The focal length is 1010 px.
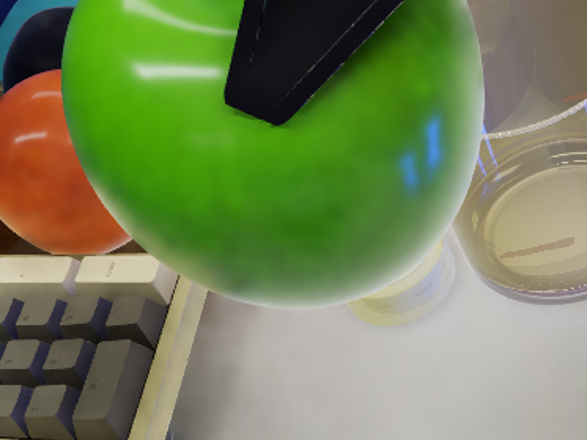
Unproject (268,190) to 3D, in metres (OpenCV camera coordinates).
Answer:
(-0.004, -0.004, 0.153)

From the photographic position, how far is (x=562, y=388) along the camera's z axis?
0.33m

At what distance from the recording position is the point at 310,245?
0.524 ft

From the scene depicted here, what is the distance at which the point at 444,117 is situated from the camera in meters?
0.16

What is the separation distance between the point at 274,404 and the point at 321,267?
0.729ft

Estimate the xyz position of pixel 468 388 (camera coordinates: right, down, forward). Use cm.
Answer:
(6.1, 5.9, 34.9)

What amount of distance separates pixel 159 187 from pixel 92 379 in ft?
0.68

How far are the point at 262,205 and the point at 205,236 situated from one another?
1.2cm

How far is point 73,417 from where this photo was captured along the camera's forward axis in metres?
0.34

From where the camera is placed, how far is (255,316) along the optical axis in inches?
16.24

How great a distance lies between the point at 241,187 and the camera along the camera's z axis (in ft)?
0.50

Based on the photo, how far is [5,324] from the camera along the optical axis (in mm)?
378

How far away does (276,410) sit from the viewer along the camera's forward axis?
0.38 meters

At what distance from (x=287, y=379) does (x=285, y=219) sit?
0.774ft

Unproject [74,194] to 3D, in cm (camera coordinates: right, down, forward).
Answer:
(-8.2, -1.0, 38.1)

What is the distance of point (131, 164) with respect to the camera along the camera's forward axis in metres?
0.16
